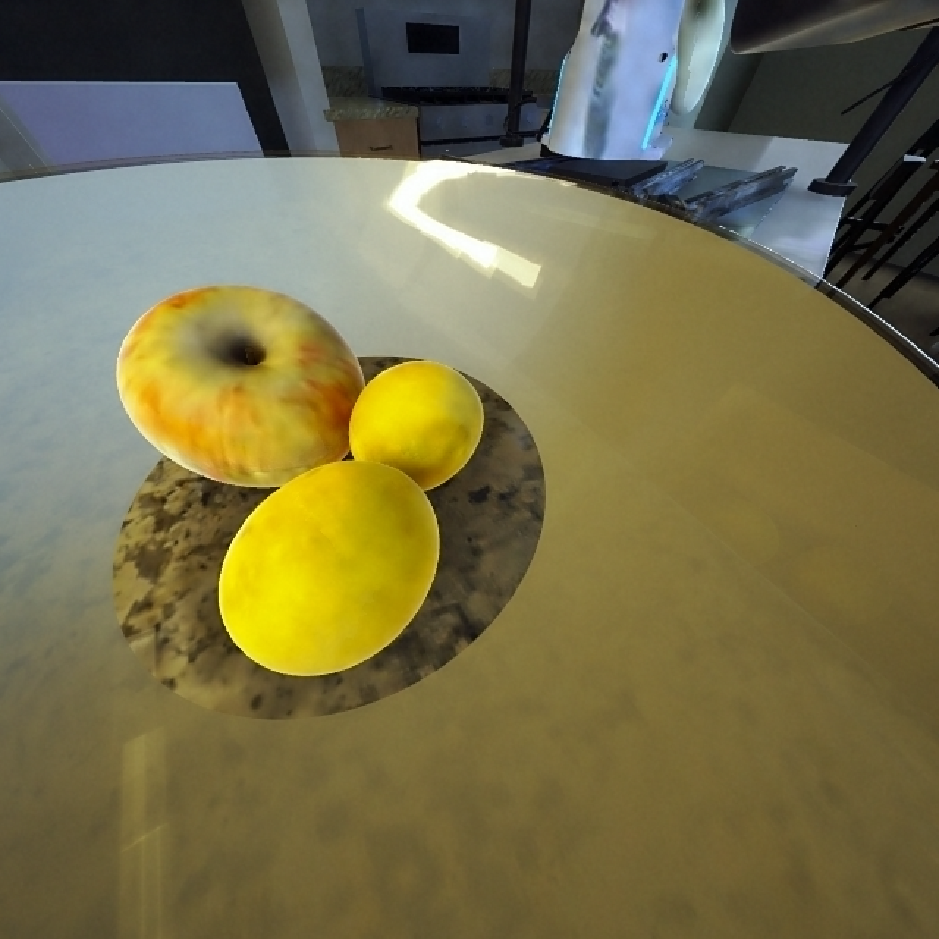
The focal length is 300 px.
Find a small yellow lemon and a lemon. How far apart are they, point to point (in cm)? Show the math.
Small yellow lemon: pixel (437, 432), depth: about 11.1 cm
Lemon: pixel (283, 592), depth: about 6.2 cm
Offset across the image: about 4.8 cm
Depth offset = 11.1 - 6.2 = 4.9 cm
Straight-line distance = sqrt(offset across the image^2 + depth offset^2) = sqrt(4.8^2 + 4.9^2) = 6.9 cm
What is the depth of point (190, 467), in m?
0.109
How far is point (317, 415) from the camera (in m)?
0.111
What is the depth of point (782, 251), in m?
0.359
